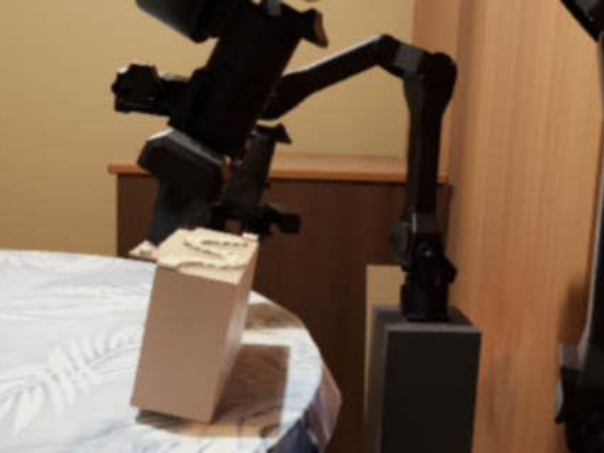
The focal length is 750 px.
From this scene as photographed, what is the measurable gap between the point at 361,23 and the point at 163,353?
1.98 m

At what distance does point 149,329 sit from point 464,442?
60.0cm

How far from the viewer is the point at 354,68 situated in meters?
1.04

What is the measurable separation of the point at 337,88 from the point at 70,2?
3.019 feet

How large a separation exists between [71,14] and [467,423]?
6.304 ft

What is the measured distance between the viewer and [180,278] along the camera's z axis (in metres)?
0.73

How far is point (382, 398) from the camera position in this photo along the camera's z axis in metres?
1.11

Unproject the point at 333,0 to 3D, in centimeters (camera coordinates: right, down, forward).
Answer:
(10.4, -75.3, 250.2)

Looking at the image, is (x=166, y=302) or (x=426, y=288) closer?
(x=166, y=302)

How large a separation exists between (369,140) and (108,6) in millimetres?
976

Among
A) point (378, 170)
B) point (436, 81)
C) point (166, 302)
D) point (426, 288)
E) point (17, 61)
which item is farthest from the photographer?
point (17, 61)

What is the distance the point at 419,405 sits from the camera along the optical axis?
3.658 feet

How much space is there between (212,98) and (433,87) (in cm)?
56.7

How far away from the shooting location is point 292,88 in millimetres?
1014

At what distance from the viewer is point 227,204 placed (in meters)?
1.04

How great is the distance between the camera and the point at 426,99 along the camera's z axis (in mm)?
1072

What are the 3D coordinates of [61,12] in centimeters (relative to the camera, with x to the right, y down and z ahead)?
(-78.3, -69.7, 243.4)

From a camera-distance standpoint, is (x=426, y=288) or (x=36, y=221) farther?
(x=36, y=221)

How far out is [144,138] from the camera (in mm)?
2525

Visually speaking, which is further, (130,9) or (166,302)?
(130,9)

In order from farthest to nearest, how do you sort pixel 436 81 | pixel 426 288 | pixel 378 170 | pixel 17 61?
1. pixel 17 61
2. pixel 378 170
3. pixel 426 288
4. pixel 436 81

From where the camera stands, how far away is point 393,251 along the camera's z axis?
1.16 m

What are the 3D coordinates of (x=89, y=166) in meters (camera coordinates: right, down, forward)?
(-0.716, -0.203, 2.525)
